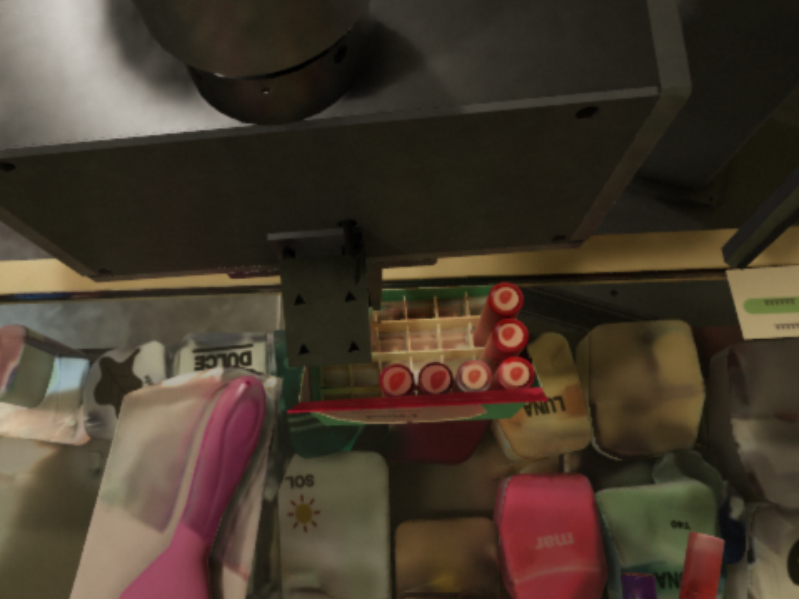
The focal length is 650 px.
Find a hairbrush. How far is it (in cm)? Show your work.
Location: (154, 561)
Edge pixels: (83, 548), (248, 578)
Size in pixels = √((248 - 83)² + (578 - 548)²) = 168 px
Actual size ≈ 10.6 cm
Depth = focal length · actual size / size in pixels = 650 · 10.6 / 168 = 41.0 cm
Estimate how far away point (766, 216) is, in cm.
23.9
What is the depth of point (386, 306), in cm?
41.1
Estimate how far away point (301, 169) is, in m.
0.151
